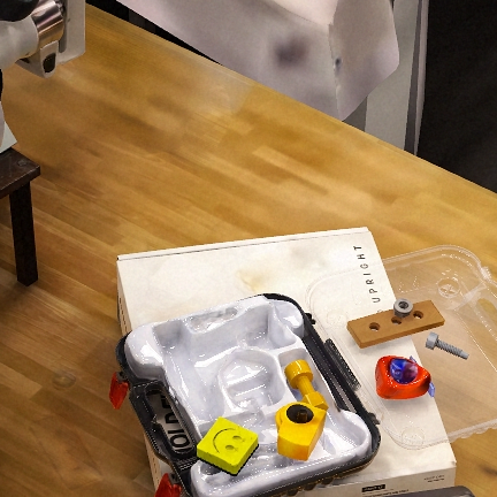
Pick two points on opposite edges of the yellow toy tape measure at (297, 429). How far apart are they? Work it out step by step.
Actual span ≈ 5.1 cm
Edges: (276, 423), (319, 437)
Apparent span = √((319 − 276)² + (437 − 423)²) = 45 px
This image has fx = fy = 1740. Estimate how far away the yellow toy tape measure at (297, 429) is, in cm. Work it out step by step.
Distance = focal length × actual span ÷ apparent span = 1740 × 5.1 ÷ 45 = 197.2 cm
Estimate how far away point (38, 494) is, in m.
2.026
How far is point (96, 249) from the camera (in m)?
2.349
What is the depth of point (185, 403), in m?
1.932
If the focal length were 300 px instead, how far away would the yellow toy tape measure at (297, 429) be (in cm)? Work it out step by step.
Distance = focal length × actual span ÷ apparent span = 300 × 5.1 ÷ 45 = 34.0 cm
